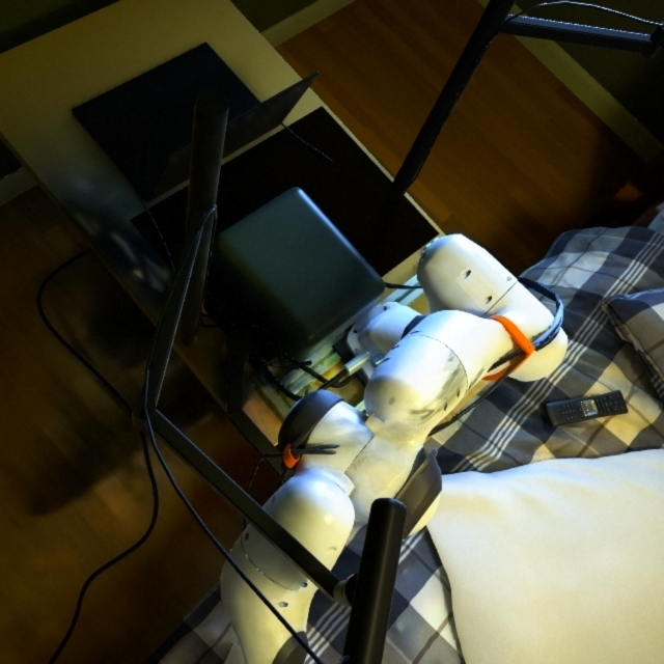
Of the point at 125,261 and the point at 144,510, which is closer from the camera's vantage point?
the point at 125,261

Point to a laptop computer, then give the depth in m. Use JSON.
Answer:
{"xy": [157, 109], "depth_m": 1.505}

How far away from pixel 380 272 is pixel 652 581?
79.7cm

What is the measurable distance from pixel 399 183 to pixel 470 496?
25.58 inches

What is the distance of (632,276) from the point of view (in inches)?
69.75

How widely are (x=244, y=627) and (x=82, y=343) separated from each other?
1.395m

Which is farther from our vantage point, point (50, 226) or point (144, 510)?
point (50, 226)

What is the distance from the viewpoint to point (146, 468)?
1.962m

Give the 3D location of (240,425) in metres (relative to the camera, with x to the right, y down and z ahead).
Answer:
(-0.162, 0.166, 1.290)

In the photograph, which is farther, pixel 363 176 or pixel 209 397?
pixel 209 397

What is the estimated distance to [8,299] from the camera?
6.715ft

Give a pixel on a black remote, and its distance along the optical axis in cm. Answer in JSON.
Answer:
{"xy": [602, 407], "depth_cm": 157.3}

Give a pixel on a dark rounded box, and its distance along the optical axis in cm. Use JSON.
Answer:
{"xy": [294, 269], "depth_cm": 132.0}

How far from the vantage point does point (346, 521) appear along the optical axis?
0.820 meters

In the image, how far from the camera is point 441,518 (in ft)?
4.581

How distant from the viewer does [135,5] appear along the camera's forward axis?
5.291ft

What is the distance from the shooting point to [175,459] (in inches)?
78.25

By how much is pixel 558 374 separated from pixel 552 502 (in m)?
0.308

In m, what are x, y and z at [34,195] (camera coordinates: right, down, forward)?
(-0.885, -0.406, 2.177)

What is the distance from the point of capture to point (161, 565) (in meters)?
1.882
